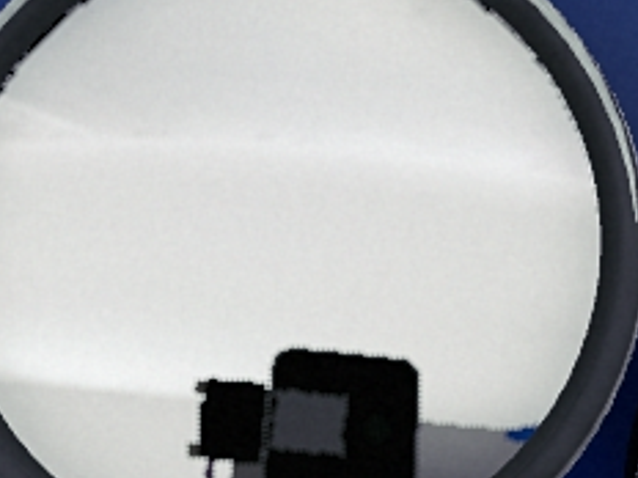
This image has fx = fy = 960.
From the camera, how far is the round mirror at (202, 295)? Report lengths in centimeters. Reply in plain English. In camera coordinates, the round mirror at (202, 295) has a depth of 10.2 cm.
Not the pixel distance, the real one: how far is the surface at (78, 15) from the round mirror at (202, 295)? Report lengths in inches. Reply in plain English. The vector from the surface at (78, 15) to the round mirror at (202, 295) has a length of 1.5 in.
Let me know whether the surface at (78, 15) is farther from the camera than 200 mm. nope
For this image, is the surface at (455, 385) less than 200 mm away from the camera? yep
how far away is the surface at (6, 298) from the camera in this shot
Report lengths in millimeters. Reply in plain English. From the lens, the surface at (6, 298) is about 103 mm away.
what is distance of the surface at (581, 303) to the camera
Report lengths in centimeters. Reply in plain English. The distance from the camera to the surface at (581, 303) is 10.3 cm.
